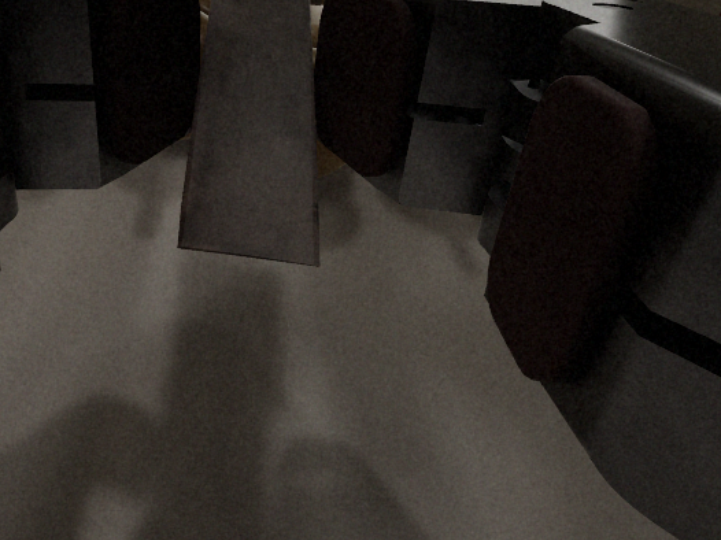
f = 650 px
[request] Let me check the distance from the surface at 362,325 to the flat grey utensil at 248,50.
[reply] About 8.1 centimetres.
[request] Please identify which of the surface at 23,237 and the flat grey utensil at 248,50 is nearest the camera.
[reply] The flat grey utensil at 248,50.
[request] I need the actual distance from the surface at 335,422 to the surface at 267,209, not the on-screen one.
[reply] About 6.9 centimetres.
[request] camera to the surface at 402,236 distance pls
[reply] About 22.9 centimetres.
